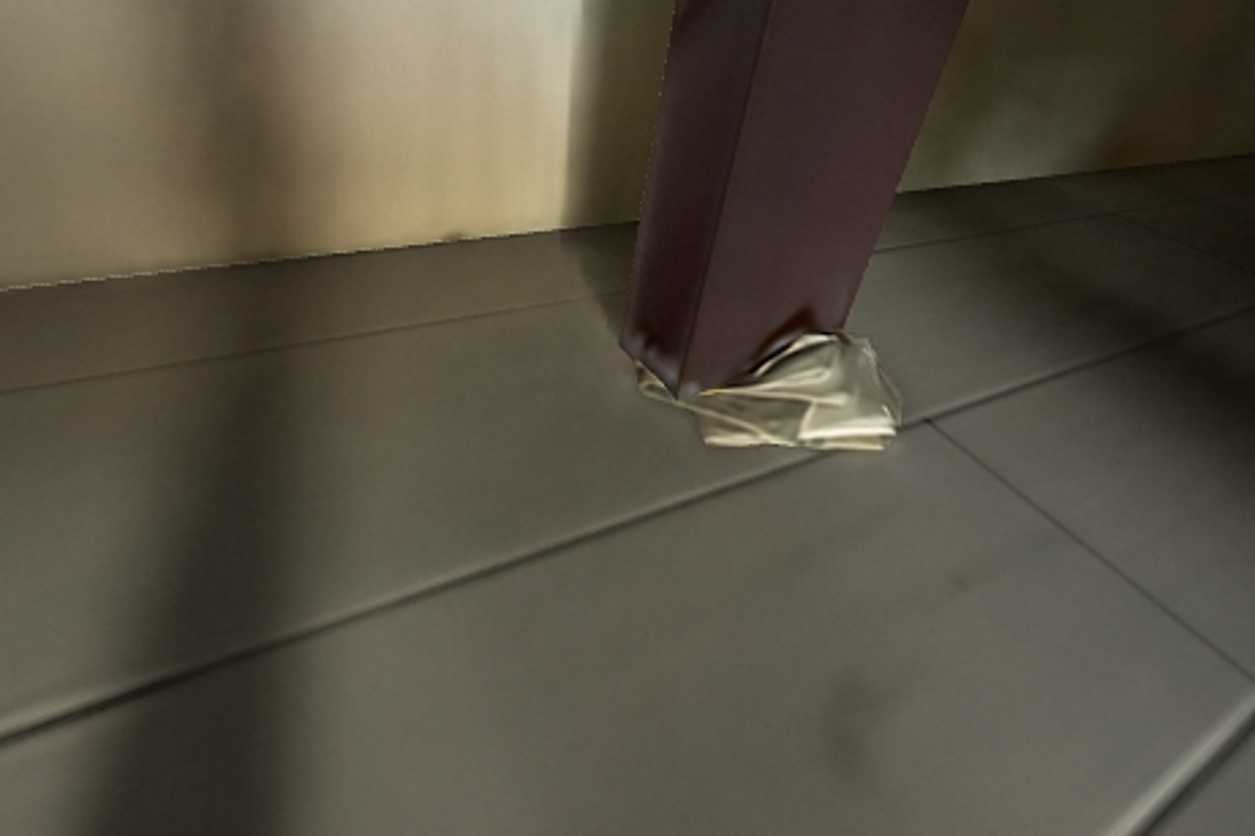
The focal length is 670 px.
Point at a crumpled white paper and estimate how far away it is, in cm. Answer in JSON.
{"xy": [848, 409], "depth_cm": 32.5}
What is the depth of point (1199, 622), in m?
0.259
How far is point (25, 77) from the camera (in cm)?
29.0
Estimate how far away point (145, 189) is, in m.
0.334
